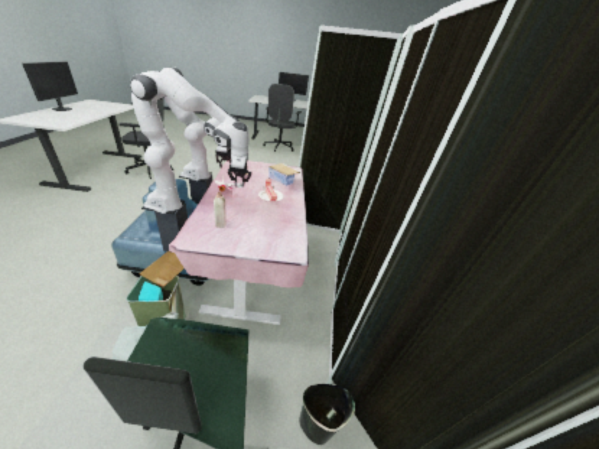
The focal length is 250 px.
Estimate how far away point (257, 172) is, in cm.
217.6
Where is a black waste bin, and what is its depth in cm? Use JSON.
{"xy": [334, 400], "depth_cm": 130.5}
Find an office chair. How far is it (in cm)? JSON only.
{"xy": [198, 376], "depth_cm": 110.3}
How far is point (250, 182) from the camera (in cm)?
200.2
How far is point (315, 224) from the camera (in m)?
2.90
